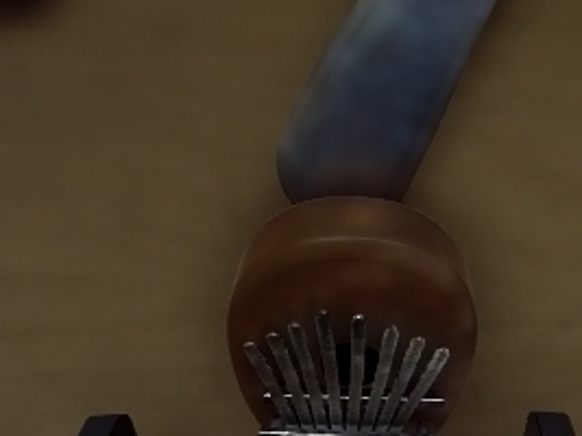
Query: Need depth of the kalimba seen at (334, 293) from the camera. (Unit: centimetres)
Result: 10.7 cm.
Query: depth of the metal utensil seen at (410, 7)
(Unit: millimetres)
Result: 97 mm.
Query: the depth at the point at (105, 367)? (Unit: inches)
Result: 6.0 in.
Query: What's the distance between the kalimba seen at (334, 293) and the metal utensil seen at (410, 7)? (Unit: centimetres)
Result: 4.9 cm.
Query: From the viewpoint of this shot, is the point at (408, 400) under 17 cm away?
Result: Yes.
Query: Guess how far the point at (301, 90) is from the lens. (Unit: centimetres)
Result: 11.0 cm.
